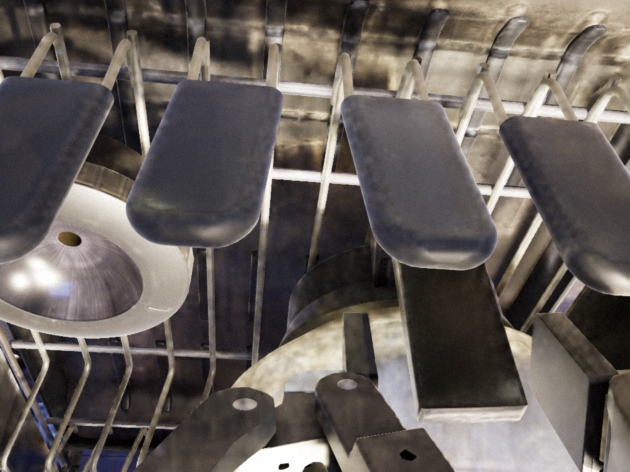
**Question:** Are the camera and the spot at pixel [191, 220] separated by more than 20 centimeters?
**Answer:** no

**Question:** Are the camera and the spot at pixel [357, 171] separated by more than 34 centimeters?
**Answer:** no

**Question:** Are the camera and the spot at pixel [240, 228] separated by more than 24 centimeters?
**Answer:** no

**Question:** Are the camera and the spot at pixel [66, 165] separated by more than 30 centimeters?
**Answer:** no

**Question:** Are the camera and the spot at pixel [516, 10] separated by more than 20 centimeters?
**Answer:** yes

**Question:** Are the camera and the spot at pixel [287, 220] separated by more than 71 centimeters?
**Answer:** no

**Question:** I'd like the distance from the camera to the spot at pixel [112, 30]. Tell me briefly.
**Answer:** 25.1 centimeters.

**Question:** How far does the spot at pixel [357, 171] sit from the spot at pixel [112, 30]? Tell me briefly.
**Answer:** About 15.0 centimeters.

